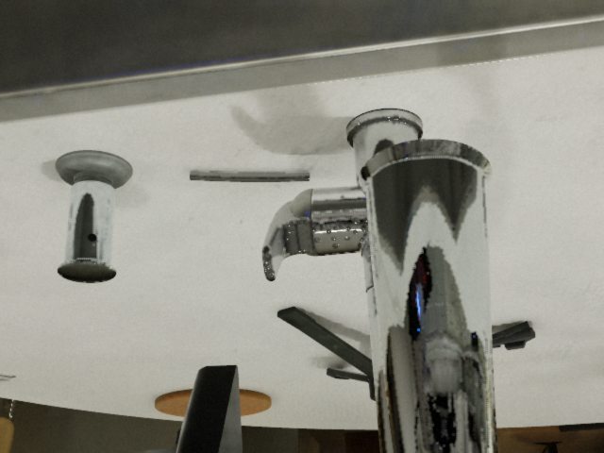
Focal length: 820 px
what depth is the chrome soap dispenser stem near (78, 262) at
Options: 53.1cm | 99.5cm
53.1cm

Need depth of the slender metal rod near (243, 176) from the camera.
Options: 59.1cm | 114.9cm
59.1cm

Is it the black tripod near (351, 358) or the spot at pixel (241, 28) that's closer to the camera?
Options: the black tripod near (351, 358) | the spot at pixel (241, 28)
the spot at pixel (241, 28)

Does the faucet lever handle near (298, 224) lie beyond 90cm of the camera?
Options: Yes | No
No

Measure how much further back the spot at pixel (344, 411) is relative to the spot at pixel (104, 143).
Options: 48.8cm | 85.9cm
85.9cm

